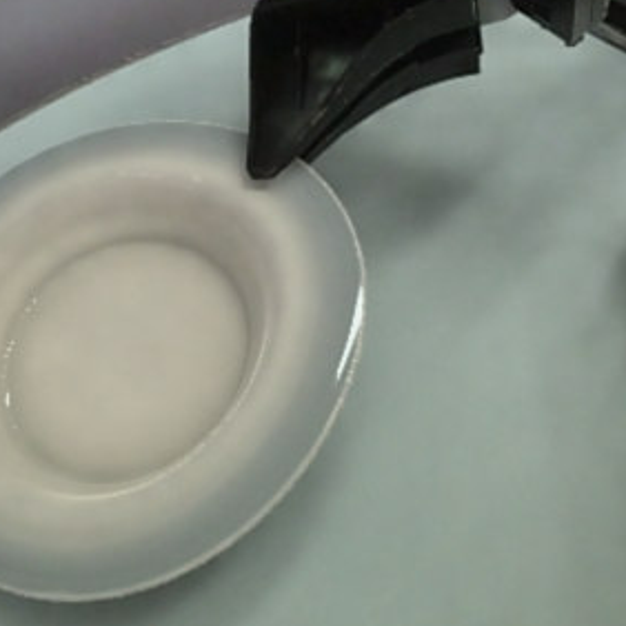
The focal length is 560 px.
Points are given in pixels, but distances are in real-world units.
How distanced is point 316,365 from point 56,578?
0.11 meters

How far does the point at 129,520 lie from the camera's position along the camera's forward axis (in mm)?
159

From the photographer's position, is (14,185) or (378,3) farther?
(14,185)

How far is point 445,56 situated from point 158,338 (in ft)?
0.58

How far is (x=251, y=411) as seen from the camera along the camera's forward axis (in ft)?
0.58

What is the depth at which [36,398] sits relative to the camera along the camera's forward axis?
0.22 metres

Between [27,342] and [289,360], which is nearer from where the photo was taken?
[289,360]

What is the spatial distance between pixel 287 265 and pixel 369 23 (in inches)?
4.69

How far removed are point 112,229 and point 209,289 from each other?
6.1cm

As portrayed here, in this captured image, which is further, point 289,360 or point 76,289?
point 76,289

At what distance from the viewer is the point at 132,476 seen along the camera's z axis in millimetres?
198

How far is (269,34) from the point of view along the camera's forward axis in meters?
0.24

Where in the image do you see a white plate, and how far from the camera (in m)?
(194, 378), 0.220 m

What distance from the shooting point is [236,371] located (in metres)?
0.22

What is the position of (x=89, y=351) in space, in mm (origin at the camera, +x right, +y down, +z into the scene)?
(-97, 17, 230)

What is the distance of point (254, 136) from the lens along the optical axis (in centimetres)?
22.9

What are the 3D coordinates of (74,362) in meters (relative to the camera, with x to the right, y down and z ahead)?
(-0.104, 0.022, 0.227)

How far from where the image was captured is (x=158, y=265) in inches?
9.95
